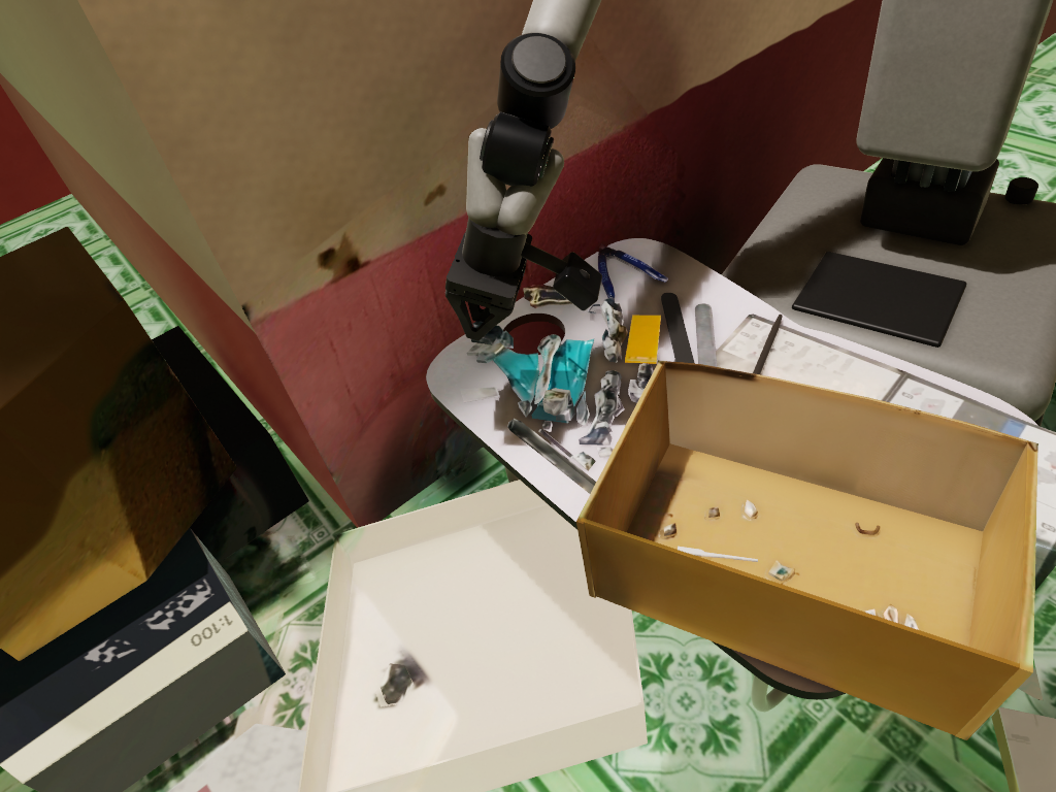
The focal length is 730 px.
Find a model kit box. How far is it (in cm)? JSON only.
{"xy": [166, 629], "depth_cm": 85.7}
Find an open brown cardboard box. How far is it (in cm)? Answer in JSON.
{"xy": [843, 441], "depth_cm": 65.2}
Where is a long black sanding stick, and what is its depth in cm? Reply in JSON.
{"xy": [670, 301], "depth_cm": 92.0}
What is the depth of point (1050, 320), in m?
0.972
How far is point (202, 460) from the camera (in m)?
0.964
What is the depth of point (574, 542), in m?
1.004
